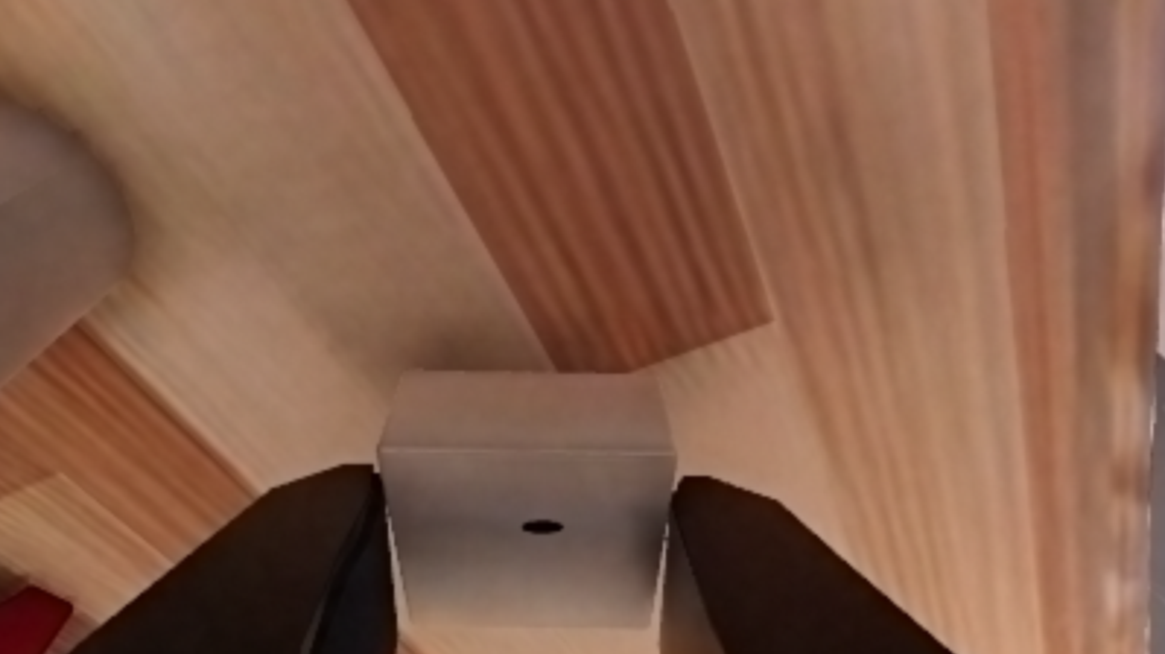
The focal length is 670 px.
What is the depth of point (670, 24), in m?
0.072
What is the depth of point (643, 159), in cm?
8.1
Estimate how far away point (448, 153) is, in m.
0.081
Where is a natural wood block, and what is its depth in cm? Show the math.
Position in the image: (535, 497)
Opposite edges: (385, 497), (668, 502)
Size in the image = √((668 - 385)² + (502 - 497)²) = 283 px
Physical size ≈ 2.9 cm
Depth = focal length · physical size / size in the image = 670 · 2.9 / 283 = 6.9 cm
